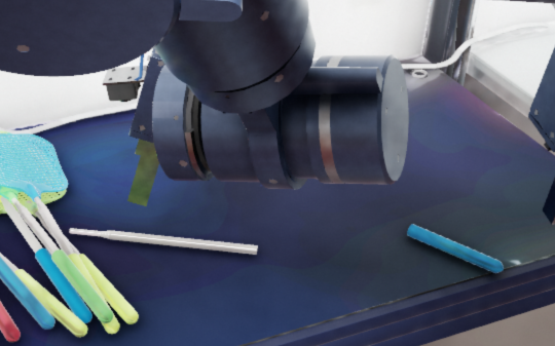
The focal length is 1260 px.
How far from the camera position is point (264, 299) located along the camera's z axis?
1.065m

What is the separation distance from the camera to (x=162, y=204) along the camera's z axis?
3.851 feet

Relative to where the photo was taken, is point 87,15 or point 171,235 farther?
point 171,235

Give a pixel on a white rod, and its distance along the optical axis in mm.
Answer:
(141, 237), 1114 mm

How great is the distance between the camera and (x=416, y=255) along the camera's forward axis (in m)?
1.142

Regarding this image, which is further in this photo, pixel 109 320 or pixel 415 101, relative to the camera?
pixel 415 101

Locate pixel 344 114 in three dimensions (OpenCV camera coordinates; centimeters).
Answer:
(3.7, -3.2, 68.8)

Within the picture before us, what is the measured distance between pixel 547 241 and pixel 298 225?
0.772ft

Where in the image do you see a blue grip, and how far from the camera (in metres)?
(470, 255), 1.131 metres

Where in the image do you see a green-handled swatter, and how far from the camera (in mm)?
[29,219], 1091 mm

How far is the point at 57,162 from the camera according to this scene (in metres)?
1.199

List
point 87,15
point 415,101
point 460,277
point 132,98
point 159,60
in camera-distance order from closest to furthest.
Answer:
1. point 87,15
2. point 159,60
3. point 132,98
4. point 460,277
5. point 415,101

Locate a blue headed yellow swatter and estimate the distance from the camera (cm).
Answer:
(59, 236), 108.2 cm

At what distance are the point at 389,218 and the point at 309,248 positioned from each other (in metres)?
0.098

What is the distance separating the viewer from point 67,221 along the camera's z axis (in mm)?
1137

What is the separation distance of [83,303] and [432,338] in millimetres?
312

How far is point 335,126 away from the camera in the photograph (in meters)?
0.690

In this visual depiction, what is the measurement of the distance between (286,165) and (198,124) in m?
0.056

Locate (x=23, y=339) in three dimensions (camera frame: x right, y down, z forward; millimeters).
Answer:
(-200, 131, 993)

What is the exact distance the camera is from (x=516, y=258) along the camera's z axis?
1152 mm

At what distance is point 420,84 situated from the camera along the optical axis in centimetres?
143.1
